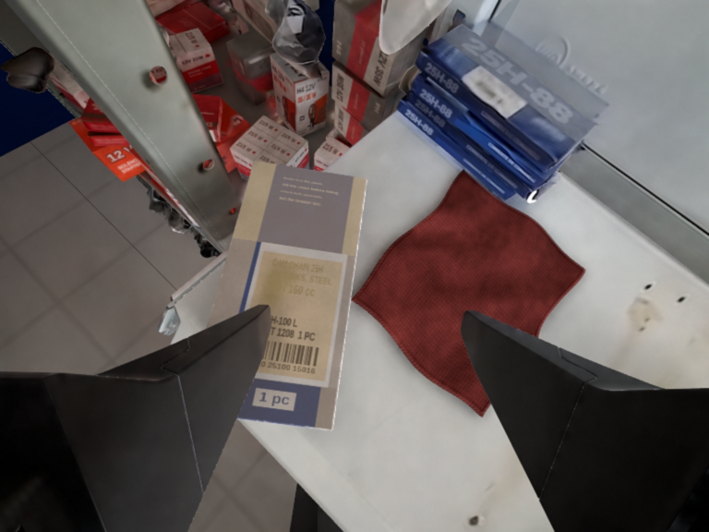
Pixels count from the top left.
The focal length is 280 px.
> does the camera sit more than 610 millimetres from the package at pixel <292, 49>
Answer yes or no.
No
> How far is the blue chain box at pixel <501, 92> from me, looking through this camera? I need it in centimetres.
20.1 centimetres
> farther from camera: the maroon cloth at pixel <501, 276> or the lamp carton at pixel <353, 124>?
The lamp carton
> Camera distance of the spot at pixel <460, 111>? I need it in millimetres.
211 millimetres
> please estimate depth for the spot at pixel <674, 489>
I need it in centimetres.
4.5 centimetres
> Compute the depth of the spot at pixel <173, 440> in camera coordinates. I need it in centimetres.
5.7 centimetres
